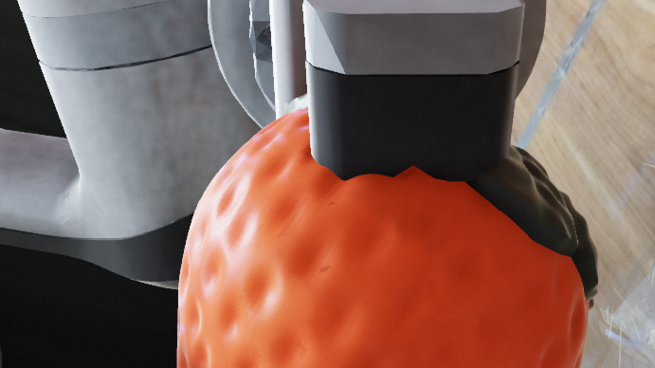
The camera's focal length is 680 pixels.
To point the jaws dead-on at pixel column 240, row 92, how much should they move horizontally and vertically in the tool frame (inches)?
left 1.3, down 0.6

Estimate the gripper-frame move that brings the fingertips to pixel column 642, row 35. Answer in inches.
right 7.1, down 2.6, forward 14.3

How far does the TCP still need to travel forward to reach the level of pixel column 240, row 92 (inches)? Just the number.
4.4

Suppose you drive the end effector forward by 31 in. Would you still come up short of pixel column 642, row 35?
no

